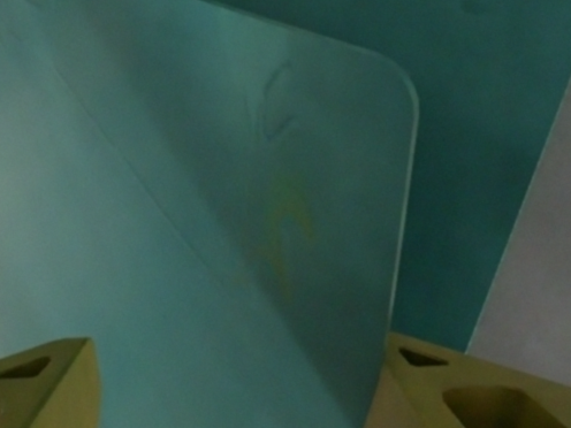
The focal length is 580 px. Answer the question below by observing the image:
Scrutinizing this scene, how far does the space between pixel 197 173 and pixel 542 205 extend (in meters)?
0.07

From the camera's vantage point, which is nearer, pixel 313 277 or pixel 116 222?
pixel 313 277

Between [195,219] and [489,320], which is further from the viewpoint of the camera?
[489,320]

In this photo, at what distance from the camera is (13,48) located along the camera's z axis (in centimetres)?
12.2

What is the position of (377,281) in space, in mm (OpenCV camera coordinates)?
(11, 8, 72)

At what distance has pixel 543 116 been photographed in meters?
0.10

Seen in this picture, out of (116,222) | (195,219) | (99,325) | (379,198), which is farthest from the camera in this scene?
(99,325)

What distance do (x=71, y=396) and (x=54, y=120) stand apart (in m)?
0.07

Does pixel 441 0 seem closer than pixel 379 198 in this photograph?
No

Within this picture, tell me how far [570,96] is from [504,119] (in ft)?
0.04

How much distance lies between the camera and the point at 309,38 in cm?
5.8

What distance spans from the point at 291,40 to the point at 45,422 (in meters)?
0.05

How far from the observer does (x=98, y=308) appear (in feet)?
0.53

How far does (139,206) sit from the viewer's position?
11.1cm

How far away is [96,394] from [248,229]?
0.04m

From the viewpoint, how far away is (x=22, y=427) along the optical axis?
0.06 metres

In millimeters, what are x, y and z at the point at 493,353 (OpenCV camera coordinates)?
(44, 30, 127)

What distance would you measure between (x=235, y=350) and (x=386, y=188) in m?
0.06

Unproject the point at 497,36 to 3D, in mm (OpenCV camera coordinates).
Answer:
(39, -33, 106)

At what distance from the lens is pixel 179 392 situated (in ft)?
0.47

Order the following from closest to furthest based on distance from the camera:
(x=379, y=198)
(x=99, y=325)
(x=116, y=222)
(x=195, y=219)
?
(x=379, y=198) < (x=195, y=219) < (x=116, y=222) < (x=99, y=325)

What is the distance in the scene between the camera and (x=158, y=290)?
0.12 m

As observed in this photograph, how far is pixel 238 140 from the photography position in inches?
2.99
